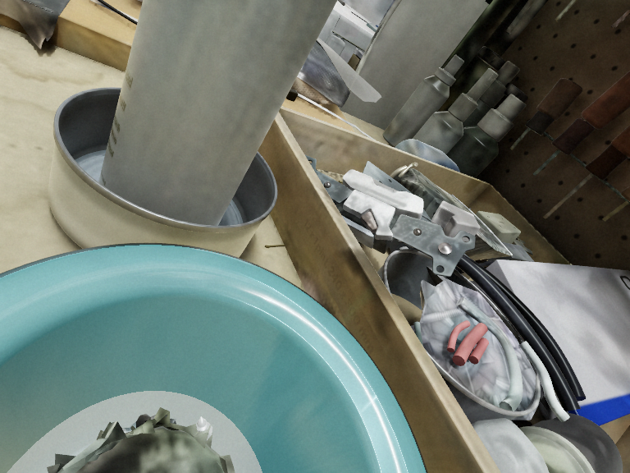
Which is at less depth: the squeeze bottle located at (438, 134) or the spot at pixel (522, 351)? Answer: The nearer one is the spot at pixel (522, 351).
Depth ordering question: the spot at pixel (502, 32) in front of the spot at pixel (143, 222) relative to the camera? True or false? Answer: False
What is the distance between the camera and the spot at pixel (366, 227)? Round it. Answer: The spot at pixel (366, 227) sits about 7 inches away.
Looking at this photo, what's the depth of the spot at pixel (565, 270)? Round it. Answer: Maybe 10 inches.
